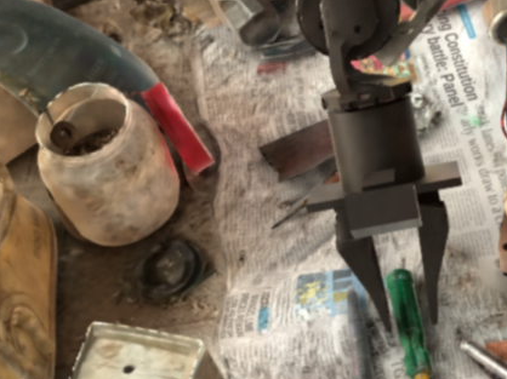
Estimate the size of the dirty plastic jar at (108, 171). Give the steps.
Real size ≈ 12.7 cm
Edge pixels: (74, 86), (136, 240)
Size in pixels = sqrt((136 - 74)^2 + (240 - 86)^2) = 166 px
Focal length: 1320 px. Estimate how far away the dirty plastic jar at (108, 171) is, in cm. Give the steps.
Depth = focal length * real size / size in pixels = 1320 * 12.7 / 166 = 101.0 cm
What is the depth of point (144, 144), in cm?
97.4
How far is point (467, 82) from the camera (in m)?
1.065
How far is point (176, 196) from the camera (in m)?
1.022
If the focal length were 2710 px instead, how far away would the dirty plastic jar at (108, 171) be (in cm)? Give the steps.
Depth = focal length * real size / size in pixels = 2710 * 12.7 / 166 = 207.3 cm
